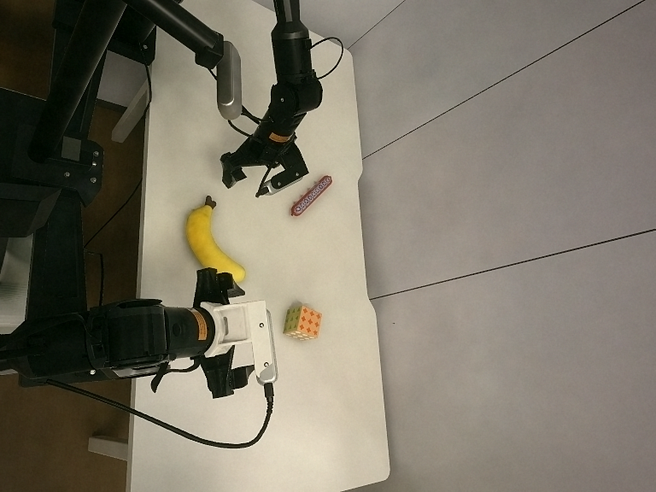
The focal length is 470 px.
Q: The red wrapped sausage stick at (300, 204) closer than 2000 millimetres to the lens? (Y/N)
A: Y
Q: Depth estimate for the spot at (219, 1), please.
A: 1151 millimetres
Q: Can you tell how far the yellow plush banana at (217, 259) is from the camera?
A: 915 millimetres
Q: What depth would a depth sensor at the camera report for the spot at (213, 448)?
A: 862 millimetres
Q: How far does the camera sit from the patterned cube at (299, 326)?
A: 983 millimetres
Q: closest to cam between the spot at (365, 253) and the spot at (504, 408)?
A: the spot at (504, 408)
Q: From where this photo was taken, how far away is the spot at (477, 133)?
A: 1049 millimetres
